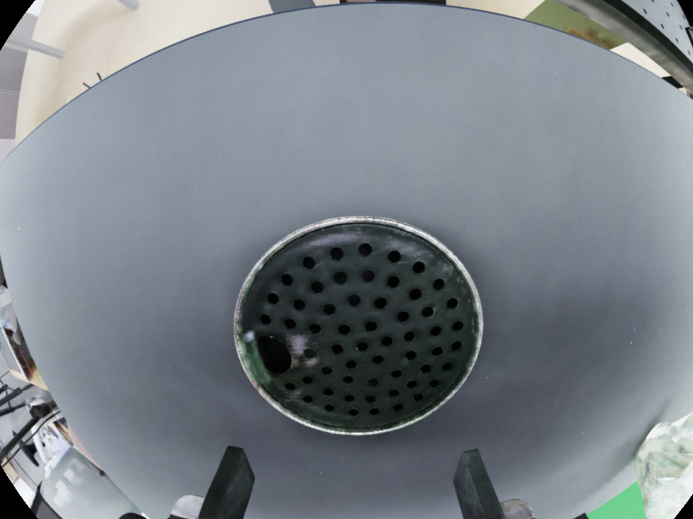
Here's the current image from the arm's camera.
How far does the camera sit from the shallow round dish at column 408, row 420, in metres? Looks like 0.10 m.
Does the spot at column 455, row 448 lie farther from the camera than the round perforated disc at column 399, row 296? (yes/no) Yes
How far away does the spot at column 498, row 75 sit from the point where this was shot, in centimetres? Looks like 10 cm.
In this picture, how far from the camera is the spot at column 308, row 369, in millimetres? Maybe 97 mm.
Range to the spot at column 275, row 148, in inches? Maybe 4 in.
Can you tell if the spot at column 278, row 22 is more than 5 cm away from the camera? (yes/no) Yes
